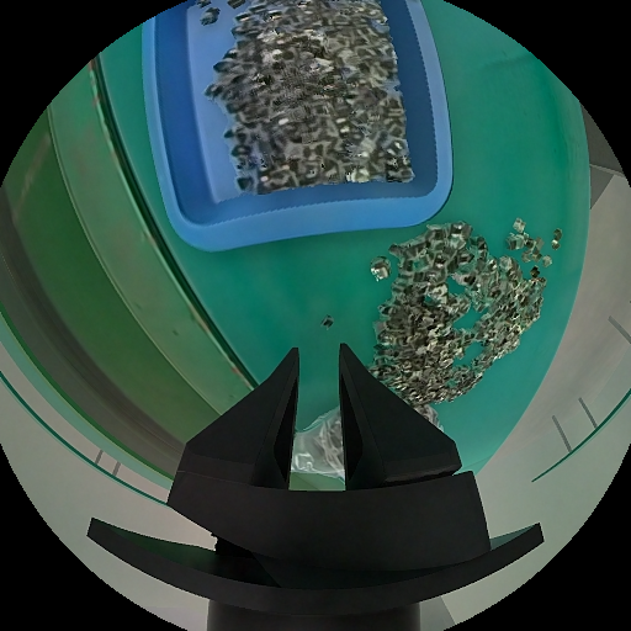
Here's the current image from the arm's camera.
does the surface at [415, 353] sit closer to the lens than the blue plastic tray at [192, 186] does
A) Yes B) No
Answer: B
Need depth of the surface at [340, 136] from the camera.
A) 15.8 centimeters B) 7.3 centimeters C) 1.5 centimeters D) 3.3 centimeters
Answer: B
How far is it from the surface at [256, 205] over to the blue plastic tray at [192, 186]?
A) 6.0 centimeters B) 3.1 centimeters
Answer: B
